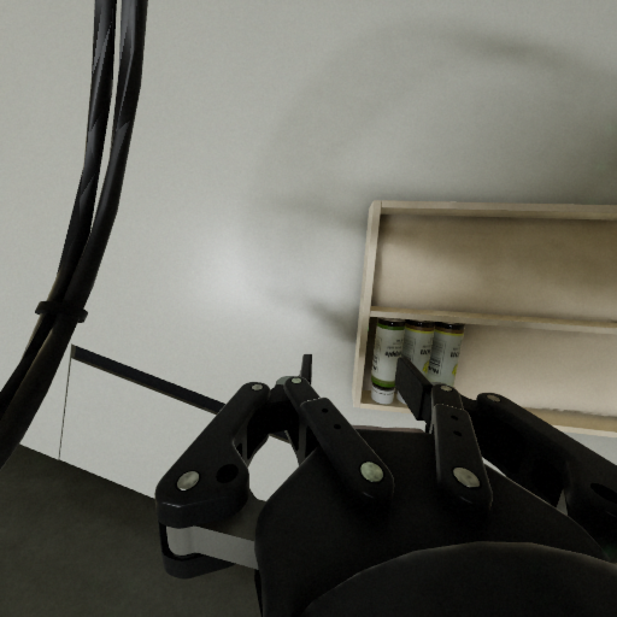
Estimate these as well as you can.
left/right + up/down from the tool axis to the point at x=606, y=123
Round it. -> 0.19 m right, 0.17 m up
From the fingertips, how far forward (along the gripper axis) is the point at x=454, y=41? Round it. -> About 0.06 m
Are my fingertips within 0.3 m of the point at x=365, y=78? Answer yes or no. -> Yes
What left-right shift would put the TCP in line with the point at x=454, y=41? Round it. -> 0.08 m right
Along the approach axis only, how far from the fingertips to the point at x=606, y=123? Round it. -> About 0.05 m
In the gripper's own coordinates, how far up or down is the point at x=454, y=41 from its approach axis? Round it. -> 0.23 m up
